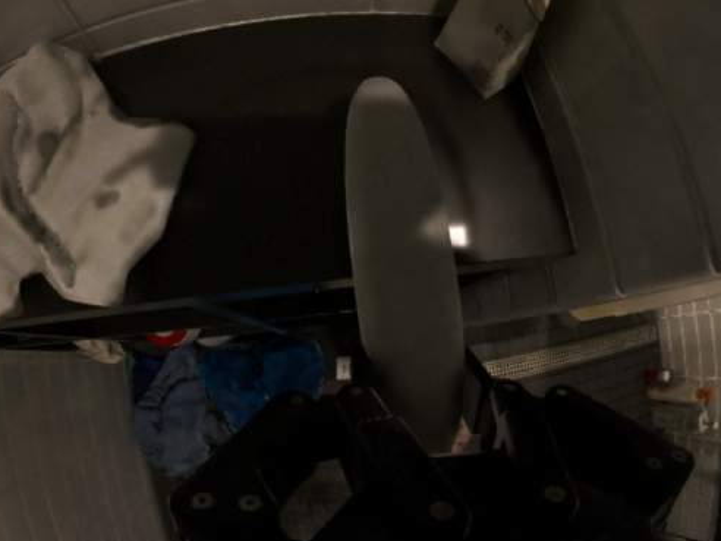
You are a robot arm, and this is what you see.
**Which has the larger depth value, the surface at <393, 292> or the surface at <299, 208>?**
The surface at <299, 208>

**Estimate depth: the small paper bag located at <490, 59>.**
0.230 m

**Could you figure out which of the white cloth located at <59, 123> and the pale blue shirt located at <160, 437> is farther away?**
The pale blue shirt

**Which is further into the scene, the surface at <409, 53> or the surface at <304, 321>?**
The surface at <304, 321>

